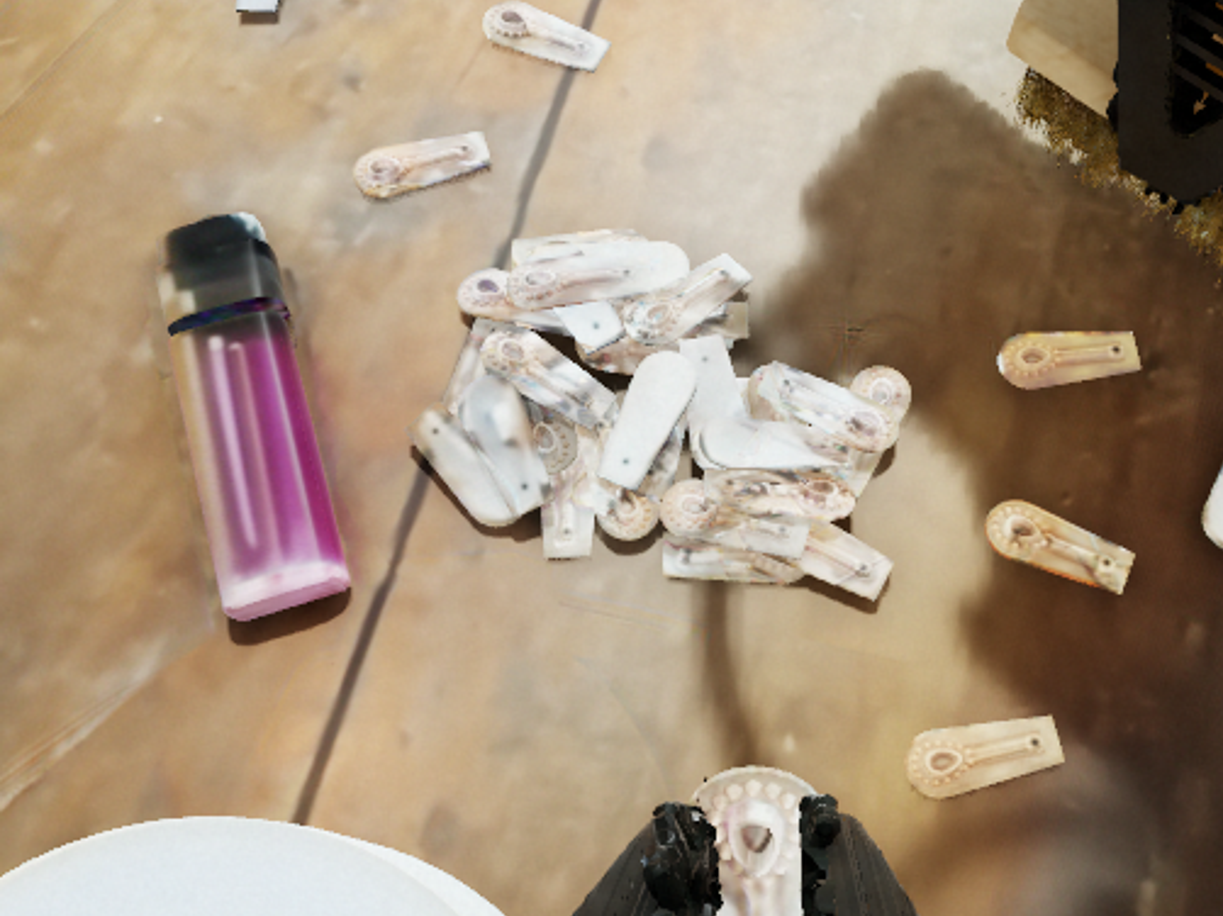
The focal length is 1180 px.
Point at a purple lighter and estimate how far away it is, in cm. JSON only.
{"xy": [269, 468], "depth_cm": 21.3}
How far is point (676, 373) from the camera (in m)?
0.221
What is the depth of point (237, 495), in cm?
21.1
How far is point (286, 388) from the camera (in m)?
0.219
